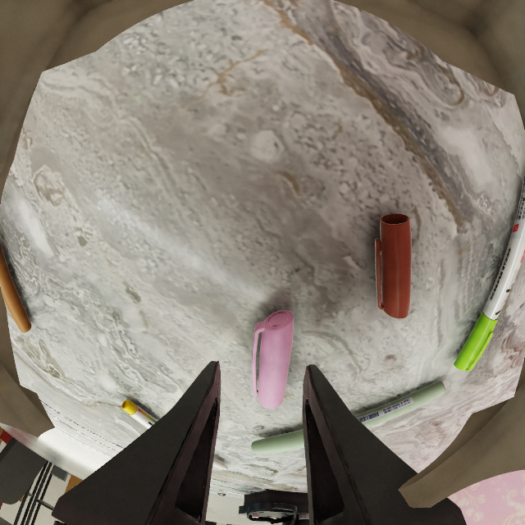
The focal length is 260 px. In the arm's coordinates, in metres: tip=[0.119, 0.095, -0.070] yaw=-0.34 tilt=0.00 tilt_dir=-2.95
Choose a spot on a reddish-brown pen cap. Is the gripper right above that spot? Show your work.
Reddish-brown pen cap: pixel (394, 307)
Where the gripper would land: (262, 363)
Gap right in the picture ≈ 0.050 m
Gap up in the picture ≈ 0.032 m
Picture right, in the arm's axes = (cos(yaw), sin(yaw)) = (cos(-0.34), sin(-0.34)) = (0.943, -0.333)
Picture up, in the arm's axes = (-sin(yaw), cos(yaw)) = (0.333, 0.943)
Move = gap right × picture right + gap up × picture up = 0.050 × (0.943, -0.333) + 0.032 × (0.333, 0.943) = (0.058, 0.014) m
New position = tip + move = (0.119, 0.095) + (0.058, 0.014) = (0.177, 0.109) m
Distance to move = √(0.058² + 0.014²) = 0.060 m
Lined up (within 0.02 m)? 0.060 ≥ 0.02, so no
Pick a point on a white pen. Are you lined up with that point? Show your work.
White pen: pixel (518, 235)
Where the gripper would land: (262, 363)
Gap right in the picture ≈ 0.117 m
Gap up in the picture ≈ 0.065 m
Picture right, in the arm's axes = (cos(yaw), sin(yaw)) = (cos(-0.34), sin(-0.34)) = (0.943, -0.333)
Picture up, in the arm's axes = (-sin(yaw), cos(yaw)) = (0.333, 0.943)
Move = gap right × picture right + gap up × picture up = 0.117 × (0.943, -0.333) + 0.065 × (0.333, 0.943) = (0.132, 0.022) m
New position = tip + move = (0.119, 0.095) + (0.132, 0.022) = (0.251, 0.117) m
Distance to move = √(0.132² + 0.022²) = 0.134 m
Lined up (within 0.02 m)? 0.134 ≥ 0.02, so no
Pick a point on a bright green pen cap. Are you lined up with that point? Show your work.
Bright green pen cap: pixel (477, 345)
Where the gripper would land: (262, 363)
Gap right in the picture ≈ 0.120 m
Gap up in the picture ≈ 0.000 m
Picture right, in the arm's axes = (cos(yaw), sin(yaw)) = (cos(-0.34), sin(-0.34)) = (0.943, -0.333)
Picture up, in the arm's axes = (-sin(yaw), cos(yaw)) = (0.333, 0.943)
Move = gap right × picture right + gap up × picture up = 0.120 × (0.943, -0.333) + 0.000 × (0.333, 0.943) = (0.113, -0.040) m
New position = tip + move = (0.119, 0.095) + (0.113, -0.040) = (0.232, 0.055) m
Distance to move = √(0.113² + (-0.040)²) = 0.120 m
Lined up (within 0.02 m)? 0.120 ≥ 0.02, so no
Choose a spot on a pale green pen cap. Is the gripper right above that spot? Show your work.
Pale green pen cap: pixel (264, 449)
Where the gripper would land: (262, 363)
Gap right in the picture ≈ 0.003 m
Gap up in the picture ≈ -0.095 m
Picture right, in the arm's axes = (cos(yaw), sin(yaw)) = (cos(-0.34), sin(-0.34)) = (0.943, -0.333)
Picture up, in the arm's axes = (-sin(yaw), cos(yaw)) = (0.333, 0.943)
Move = gap right × picture right + gap up × picture up = 0.003 × (0.943, -0.333) + (-0.095) × (0.333, 0.943) = (-0.029, -0.091) m
New position = tip + move = (0.119, 0.095) + (-0.029, -0.091) = (0.090, 0.004) m
Distance to move = √((-0.029)² + (-0.091)²) = 0.096 m
Lined up (within 0.02 m)? 0.096 ≥ 0.02, so no
